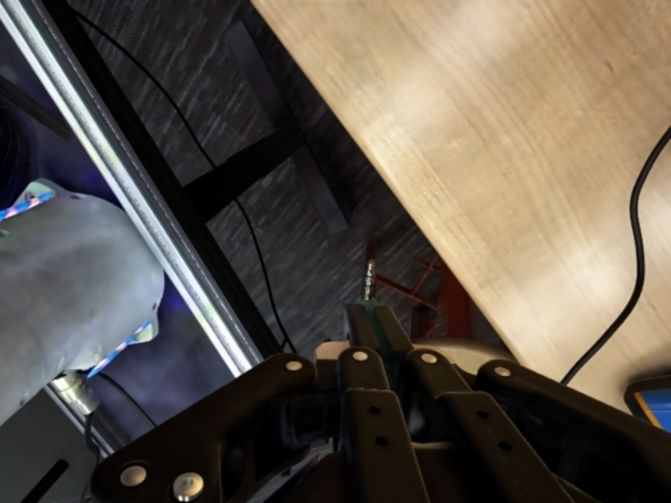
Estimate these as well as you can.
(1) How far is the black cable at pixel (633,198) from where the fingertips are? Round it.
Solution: That's about 0.13 m.
